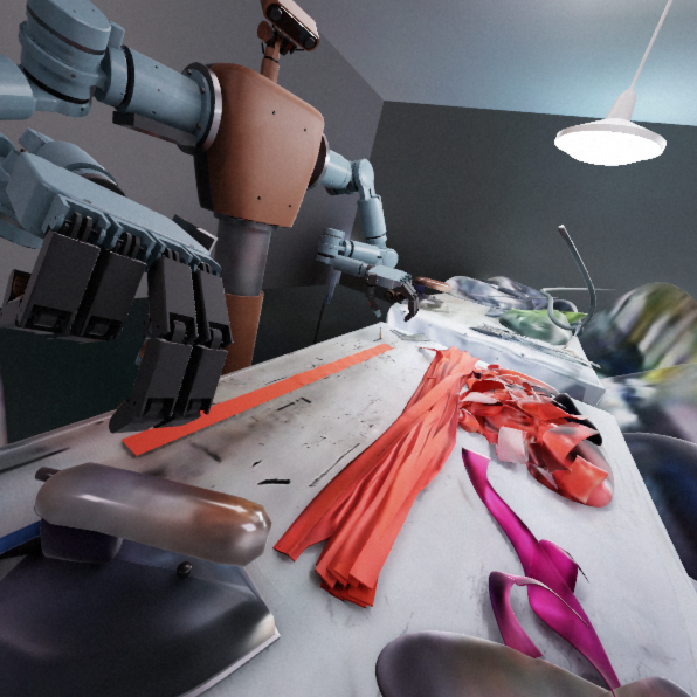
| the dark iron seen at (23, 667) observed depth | 19 centimetres |
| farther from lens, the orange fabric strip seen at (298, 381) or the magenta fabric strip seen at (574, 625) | the orange fabric strip |
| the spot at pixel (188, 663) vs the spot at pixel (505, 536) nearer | the spot at pixel (188, 663) |
